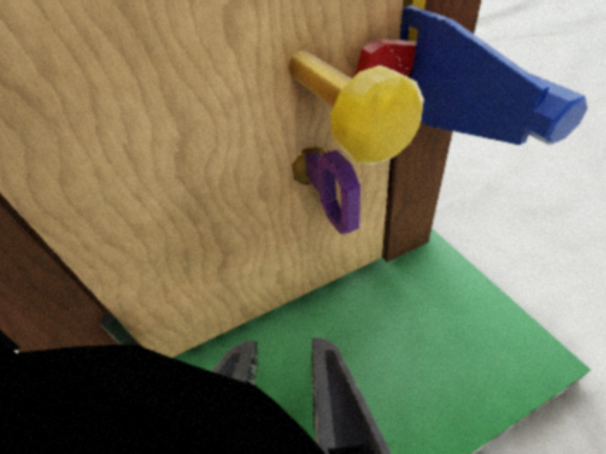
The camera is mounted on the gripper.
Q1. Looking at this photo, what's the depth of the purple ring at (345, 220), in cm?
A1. around 14.0 cm

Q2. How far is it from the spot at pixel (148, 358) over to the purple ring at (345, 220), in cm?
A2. around 12.6 cm

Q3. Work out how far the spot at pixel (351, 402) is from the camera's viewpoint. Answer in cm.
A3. around 8.6 cm

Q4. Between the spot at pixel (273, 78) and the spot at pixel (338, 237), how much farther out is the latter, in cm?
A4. around 7.4 cm

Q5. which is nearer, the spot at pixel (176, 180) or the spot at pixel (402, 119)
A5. the spot at pixel (402, 119)

